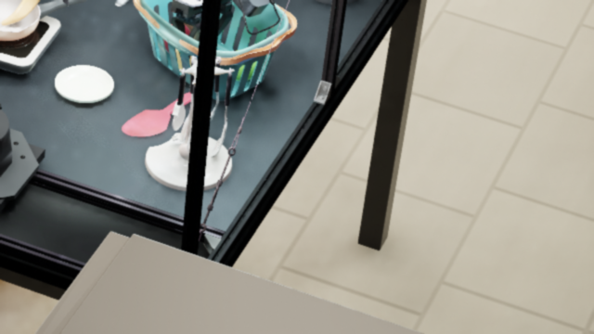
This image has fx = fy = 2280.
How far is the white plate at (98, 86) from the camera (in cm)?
372.4
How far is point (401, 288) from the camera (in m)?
4.643
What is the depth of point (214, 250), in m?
3.493
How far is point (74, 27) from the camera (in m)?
3.936
